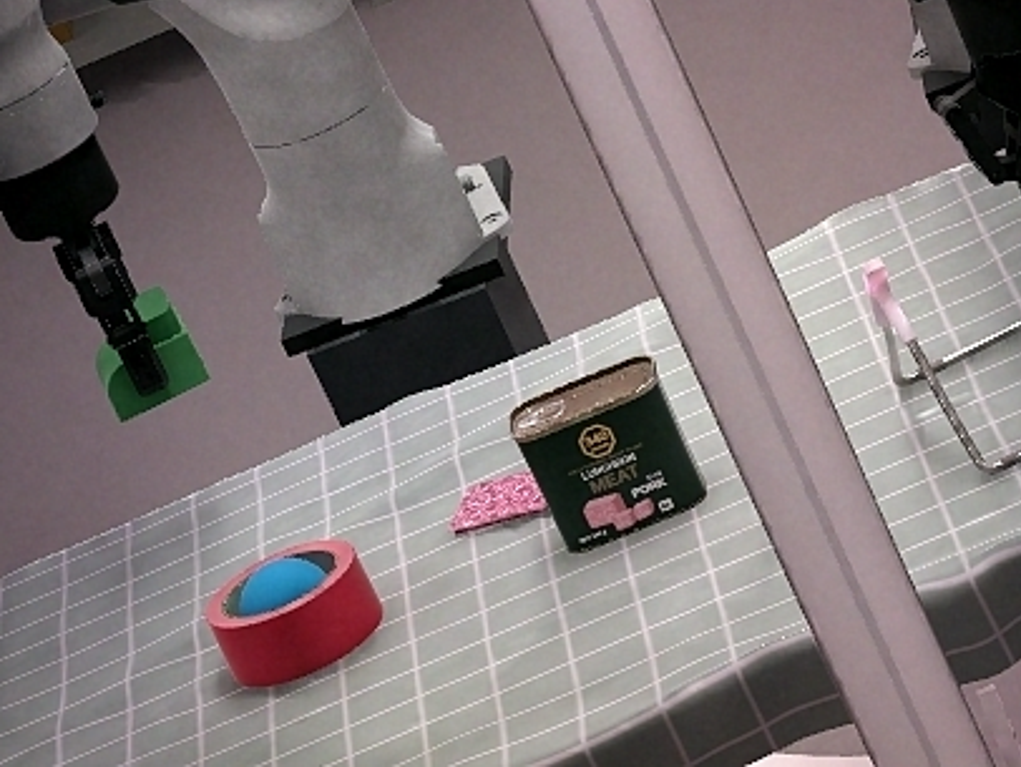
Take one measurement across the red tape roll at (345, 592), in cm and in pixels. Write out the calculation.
Physical size ~ 10.0 cm
Edges: (221, 650), (366, 577)
Apparent size = sqrt((366 - 221)**2 + (650 - 577)**2) = 162 px
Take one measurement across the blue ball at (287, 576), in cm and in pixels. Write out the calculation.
Physical size ~ 4.9 cm
Edges: (241, 600), (313, 564)
Apparent size = sqrt((313 - 241)**2 + (600 - 564)**2) = 80 px
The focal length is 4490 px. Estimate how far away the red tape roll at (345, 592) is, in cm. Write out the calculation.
Depth = focal length * physical size / apparent size = 4490 * 10.0 / 162 = 277.2 cm
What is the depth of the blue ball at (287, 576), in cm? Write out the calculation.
Depth = focal length * physical size / apparent size = 4490 * 4.9 / 80 = 275.0 cm
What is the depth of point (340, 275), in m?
3.228
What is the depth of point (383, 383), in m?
3.250
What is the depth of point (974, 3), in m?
2.602
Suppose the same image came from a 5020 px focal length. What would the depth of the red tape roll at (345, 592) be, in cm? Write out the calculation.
Depth = focal length * physical size / apparent size = 5020 * 10.0 / 162 = 309.9 cm
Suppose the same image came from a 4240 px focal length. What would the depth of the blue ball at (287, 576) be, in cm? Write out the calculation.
Depth = focal length * physical size / apparent size = 4240 * 4.9 / 80 = 259.7 cm
